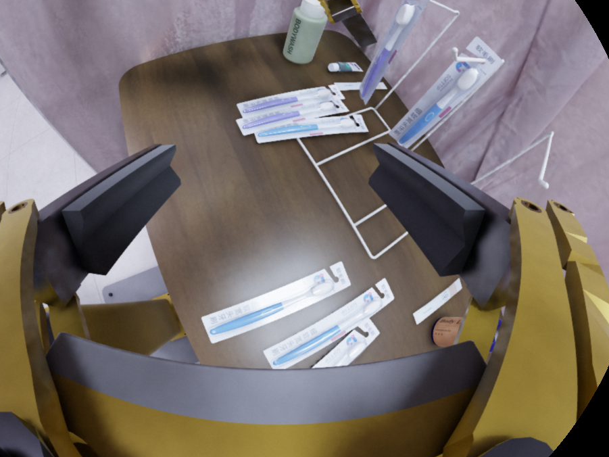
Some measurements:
The fingertips would draw even with the white wire rack at column 343, row 210 after a forward move of 23.1 centimeters.
The horizontal and vertical correction to target the surface at column 207, row 99 is 13.2 centimeters to the left and 2.0 centimeters up.
Depth aside, aligning with the toothbrush packet at column 345, row 351 needs a move of 10.3 centimeters to the right and 30.4 centimeters down.
The blue toothbrush packet at column 445, row 92 lies roughly 27.0 centimeters from the fingertips.
Lining up the fingers on the white wire rack at column 343, row 210 means moving them 10.9 centimeters to the right and 15.1 centimeters down.
